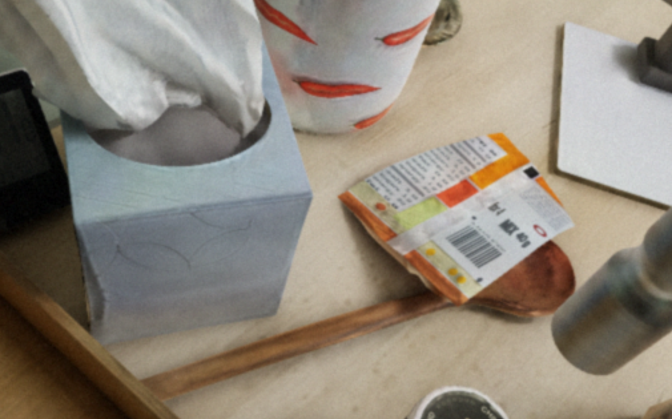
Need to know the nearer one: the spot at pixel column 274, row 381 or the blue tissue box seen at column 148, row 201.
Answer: Of the spot at pixel column 274, row 381 and the blue tissue box seen at column 148, row 201, the camera is closer to the blue tissue box seen at column 148, row 201.
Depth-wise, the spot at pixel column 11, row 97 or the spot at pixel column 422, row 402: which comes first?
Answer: The spot at pixel column 11, row 97 and the spot at pixel column 422, row 402 differ in depth, and the closer of them is the spot at pixel column 422, row 402.
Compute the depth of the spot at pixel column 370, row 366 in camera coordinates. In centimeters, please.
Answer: The spot at pixel column 370, row 366 is at a depth of 43.5 cm.
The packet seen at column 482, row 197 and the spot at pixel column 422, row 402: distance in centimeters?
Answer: From the packet seen at column 482, row 197 to the spot at pixel column 422, row 402 it is 19.3 cm.
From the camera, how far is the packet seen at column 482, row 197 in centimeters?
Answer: Looking through the camera, the packet seen at column 482, row 197 is about 48.9 cm away.
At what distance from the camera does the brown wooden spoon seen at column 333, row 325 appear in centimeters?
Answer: In this image, the depth of the brown wooden spoon seen at column 333, row 325 is roughly 43.1 cm.
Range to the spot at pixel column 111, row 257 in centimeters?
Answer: In this image, the depth of the spot at pixel column 111, row 257 is roughly 32.8 cm.
